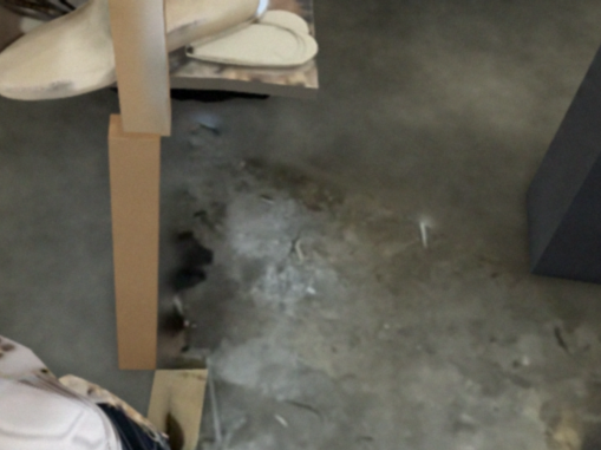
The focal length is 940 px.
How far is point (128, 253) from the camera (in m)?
0.95
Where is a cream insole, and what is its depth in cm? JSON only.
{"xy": [282, 20], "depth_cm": 87.0}
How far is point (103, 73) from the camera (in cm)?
79.3
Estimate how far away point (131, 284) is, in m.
0.99
